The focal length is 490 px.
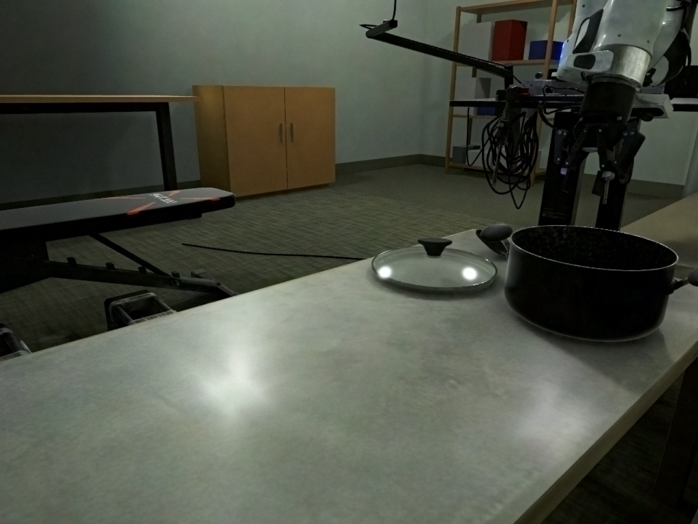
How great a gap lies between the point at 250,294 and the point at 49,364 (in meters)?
0.307

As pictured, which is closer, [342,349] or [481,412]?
[481,412]

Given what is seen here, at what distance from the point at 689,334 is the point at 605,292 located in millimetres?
179

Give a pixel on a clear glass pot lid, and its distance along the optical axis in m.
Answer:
(423, 273), 0.854 m

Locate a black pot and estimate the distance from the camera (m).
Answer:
(577,286), 0.648 m

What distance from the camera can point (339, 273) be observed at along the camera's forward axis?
92.6cm

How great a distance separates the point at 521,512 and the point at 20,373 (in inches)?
22.53

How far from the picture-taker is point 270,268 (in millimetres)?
2245

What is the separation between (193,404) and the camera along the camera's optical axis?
53.4 centimetres

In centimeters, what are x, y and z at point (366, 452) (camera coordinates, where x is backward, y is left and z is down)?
(-46.6, -1.6, 18.1)

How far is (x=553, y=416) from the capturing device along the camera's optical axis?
521 mm

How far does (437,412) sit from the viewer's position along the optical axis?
0.526 m

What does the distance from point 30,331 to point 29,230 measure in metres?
0.450

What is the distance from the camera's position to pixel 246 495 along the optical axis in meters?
0.415

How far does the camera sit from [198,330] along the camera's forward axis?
0.700m

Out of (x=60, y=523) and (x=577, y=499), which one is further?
(x=577, y=499)

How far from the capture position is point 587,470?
0.479 metres

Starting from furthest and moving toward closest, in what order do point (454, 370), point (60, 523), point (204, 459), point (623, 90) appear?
point (623, 90)
point (454, 370)
point (204, 459)
point (60, 523)

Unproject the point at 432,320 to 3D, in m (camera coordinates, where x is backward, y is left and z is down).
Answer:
(-0.738, -0.125, 0.088)
